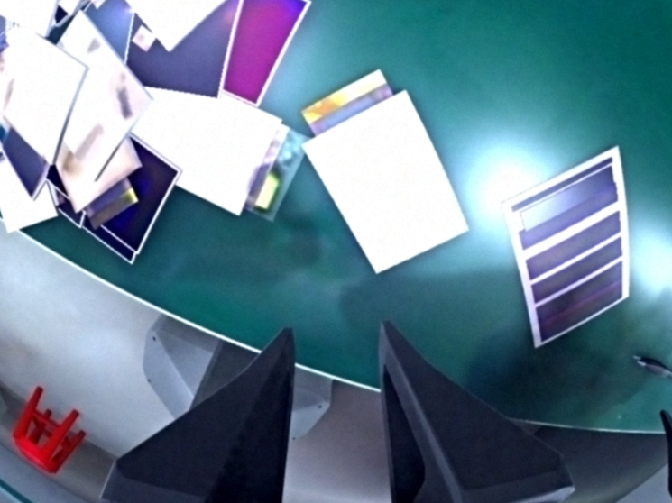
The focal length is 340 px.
Looking through the camera, the white rectangular panel located at 40,5 is about eight centimetres away.
The white panel located at 353,161 is approximately four centimetres in width.
The real-world distance between the white panel located at 353,161 and the white rectangular panel located at 40,5 is approximately fifteen centimetres.
